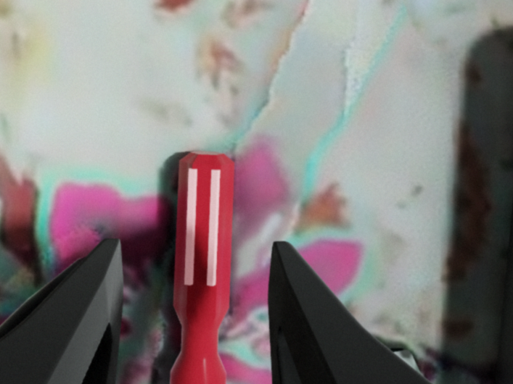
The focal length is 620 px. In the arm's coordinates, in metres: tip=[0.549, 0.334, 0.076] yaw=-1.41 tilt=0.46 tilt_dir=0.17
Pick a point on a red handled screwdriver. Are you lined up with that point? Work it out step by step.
Red handled screwdriver: pixel (199, 242)
Spot straight below the gripper: (197, 234)
Offset right in the image ≈ 0.001 m
Offset up in the image ≈ -0.002 m
Image right, in the arm's axes = (cos(yaw), sin(yaw)) = (cos(-1.41), sin(-1.41)) = (0.160, -0.987)
Image up, in the arm's axes = (-sin(yaw), cos(yaw)) = (0.987, 0.160)
Move = offset right · image right + offset up · image up = 0.001 · (0.160, -0.987) + (-0.002) · (0.987, 0.160) = (-0.002, -0.001) m
Goal = tip + move = (0.549, 0.334) + (-0.002, -0.001) = (0.547, 0.333) m
Distance to move = √((-0.002)² + (-0.001)²) = 0.002 m
Lined up (within 0.02 m)? 0.002 < 0.02, so yes
